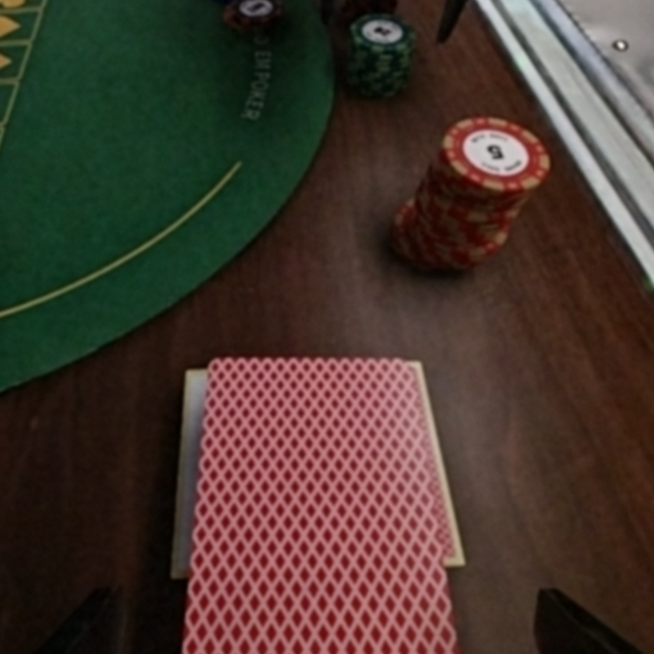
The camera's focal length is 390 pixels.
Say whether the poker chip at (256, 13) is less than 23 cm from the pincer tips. no
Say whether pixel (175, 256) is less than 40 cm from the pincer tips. yes
